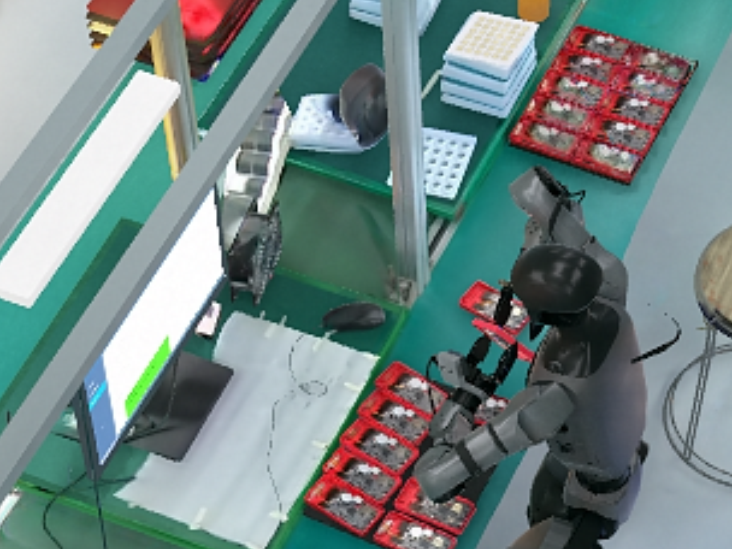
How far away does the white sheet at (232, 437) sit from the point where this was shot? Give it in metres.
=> It's 4.37 metres away.
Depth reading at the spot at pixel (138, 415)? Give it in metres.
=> 4.31 metres from the camera.
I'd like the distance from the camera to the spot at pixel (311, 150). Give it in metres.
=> Depth: 4.81 metres.
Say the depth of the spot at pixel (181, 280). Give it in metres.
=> It's roughly 4.30 metres from the lens.
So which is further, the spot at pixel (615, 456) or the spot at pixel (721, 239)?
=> The spot at pixel (721, 239) is more distant.
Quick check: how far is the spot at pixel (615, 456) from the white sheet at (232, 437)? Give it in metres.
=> ~0.67 metres
